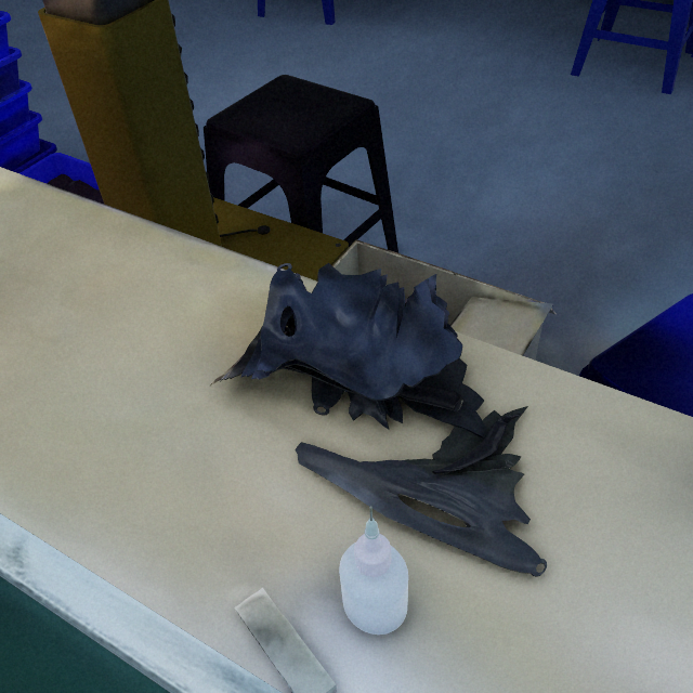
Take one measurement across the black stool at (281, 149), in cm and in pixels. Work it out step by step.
Physical size ≈ 44.8 cm
Edges: (204, 126), (388, 181)
Size in the image = √((388 - 204)² + (181 - 126)²) = 192 px
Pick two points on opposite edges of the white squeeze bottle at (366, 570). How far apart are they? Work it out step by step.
Physical size ≈ 4.2 cm
Edges: (339, 570), (408, 570)
Size in the image = 408 - 339 = 69 px
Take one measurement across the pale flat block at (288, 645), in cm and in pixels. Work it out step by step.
Physical size ≈ 2.2 cm
Edges: (269, 659), (299, 637)
Size in the image = √((299 - 269)² + (659 - 637)²) = 37 px
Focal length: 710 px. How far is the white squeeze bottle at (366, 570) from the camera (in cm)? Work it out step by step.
Depth = focal length × physical size / size in the image = 710 × 4.2 / 69 = 43.2 cm
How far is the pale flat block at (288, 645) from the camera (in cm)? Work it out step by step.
Depth = focal length × physical size / size in the image = 710 × 2.2 / 37 = 42.2 cm
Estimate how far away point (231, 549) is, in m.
0.498
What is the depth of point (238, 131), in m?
1.511
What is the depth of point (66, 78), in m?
1.091
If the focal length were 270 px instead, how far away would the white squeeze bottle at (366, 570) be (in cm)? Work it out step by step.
Depth = focal length × physical size / size in the image = 270 × 4.2 / 69 = 16.4 cm
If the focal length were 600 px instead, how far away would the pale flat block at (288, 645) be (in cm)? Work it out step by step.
Depth = focal length × physical size / size in the image = 600 × 2.2 / 37 = 35.7 cm
